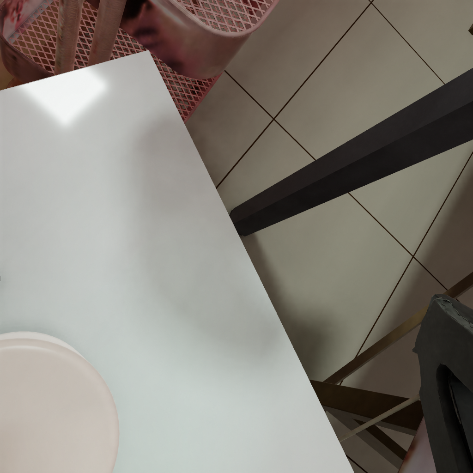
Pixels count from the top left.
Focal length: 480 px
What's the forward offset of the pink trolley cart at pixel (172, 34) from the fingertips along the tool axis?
17 in.

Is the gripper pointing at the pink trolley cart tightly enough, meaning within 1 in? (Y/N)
N.

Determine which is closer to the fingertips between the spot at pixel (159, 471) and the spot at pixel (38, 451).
The spot at pixel (38, 451).

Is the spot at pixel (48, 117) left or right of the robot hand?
Left.

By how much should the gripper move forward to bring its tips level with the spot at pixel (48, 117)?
8 in.

